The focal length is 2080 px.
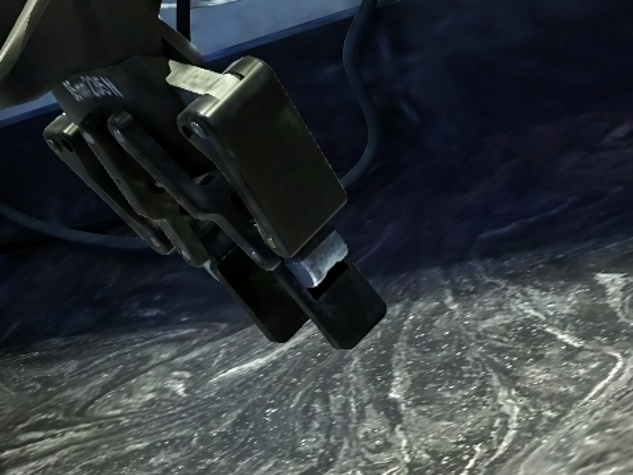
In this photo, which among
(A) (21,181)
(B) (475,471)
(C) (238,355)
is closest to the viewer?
(B) (475,471)

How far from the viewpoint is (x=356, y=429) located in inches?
39.89

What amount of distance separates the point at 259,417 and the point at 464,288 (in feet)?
0.42

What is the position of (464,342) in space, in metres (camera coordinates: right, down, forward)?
(0.074, 0.053, 1.041)

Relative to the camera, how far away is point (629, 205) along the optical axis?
1091 millimetres

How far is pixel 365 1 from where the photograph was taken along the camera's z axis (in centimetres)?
132.1

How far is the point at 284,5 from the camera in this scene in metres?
1.40

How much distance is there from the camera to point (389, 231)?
4.138 feet

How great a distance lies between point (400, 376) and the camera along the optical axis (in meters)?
1.04

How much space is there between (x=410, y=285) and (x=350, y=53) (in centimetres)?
22.4

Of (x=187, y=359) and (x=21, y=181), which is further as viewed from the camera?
(x=21, y=181)

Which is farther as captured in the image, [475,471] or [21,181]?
[21,181]

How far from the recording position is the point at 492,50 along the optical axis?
4.212 ft

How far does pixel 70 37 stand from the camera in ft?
2.02

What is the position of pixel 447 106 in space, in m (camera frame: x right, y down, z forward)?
(0.084, -0.084, 1.335)

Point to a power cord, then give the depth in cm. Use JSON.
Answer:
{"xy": [373, 151], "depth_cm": 135.4}

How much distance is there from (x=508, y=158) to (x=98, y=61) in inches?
26.57

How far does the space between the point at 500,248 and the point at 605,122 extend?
14.3 centimetres
